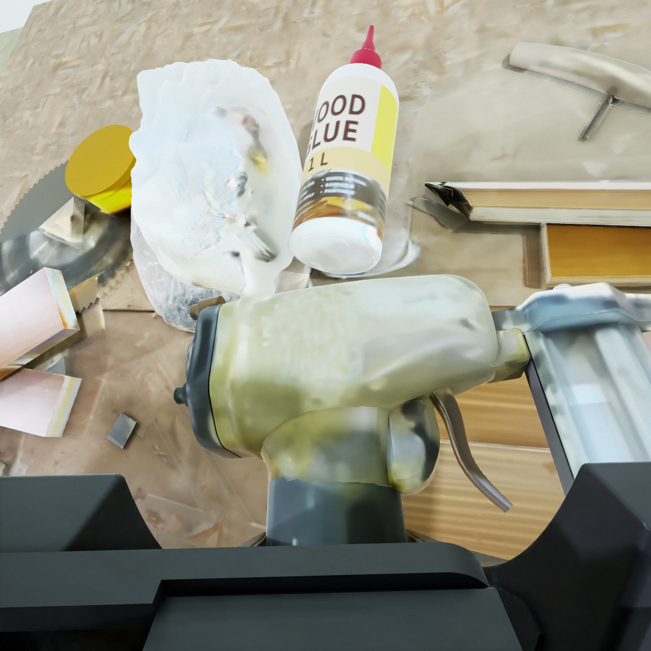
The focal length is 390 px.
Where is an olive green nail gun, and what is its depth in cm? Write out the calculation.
Position in the image: (315, 367)
Opposite edges: (408, 276), (419, 491)
Span in pixels = √((419 - 408)² + (491 - 276)²) = 215 px
Actual span ≈ 7.8 cm
Distance from the camera = focal length · actual span / span in pixels = 390 · 7.8 / 215 = 14.1 cm
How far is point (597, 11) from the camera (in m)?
0.376
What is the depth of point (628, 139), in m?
0.327
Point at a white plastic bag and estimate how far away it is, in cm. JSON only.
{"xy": [227, 116], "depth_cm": 25.8}
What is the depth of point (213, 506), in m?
0.327
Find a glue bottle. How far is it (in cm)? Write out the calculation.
Position in the image: (336, 190)
Opposite edges: (330, 272), (371, 65)
Span in pixels = √((371 - 330)² + (272 - 65)²) = 211 px
Actual span ≈ 17.8 cm
Distance from the camera = focal length · actual span / span in pixels = 390 · 17.8 / 211 = 32.9 cm
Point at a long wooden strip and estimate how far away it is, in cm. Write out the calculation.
Position in the image: (572, 202)
Opposite edges: (537, 181), (537, 222)
Span in pixels = 222 - 181 = 41 px
Actual span ≈ 3.1 cm
Distance from the camera = focal length · actual span / span in pixels = 390 · 3.1 / 41 = 29.5 cm
